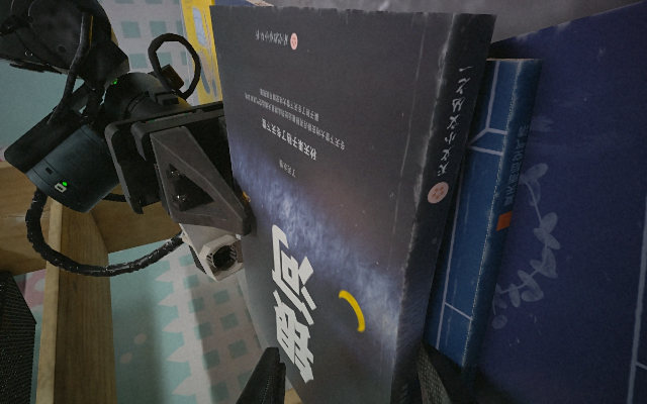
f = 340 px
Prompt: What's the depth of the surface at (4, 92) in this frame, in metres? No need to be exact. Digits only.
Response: 0.64

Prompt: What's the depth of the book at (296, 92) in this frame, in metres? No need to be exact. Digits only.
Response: 0.12

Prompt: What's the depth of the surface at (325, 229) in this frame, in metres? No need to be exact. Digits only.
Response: 0.13

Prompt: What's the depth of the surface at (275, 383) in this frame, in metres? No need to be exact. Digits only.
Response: 0.11

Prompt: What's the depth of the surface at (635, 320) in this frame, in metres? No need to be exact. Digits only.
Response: 0.07

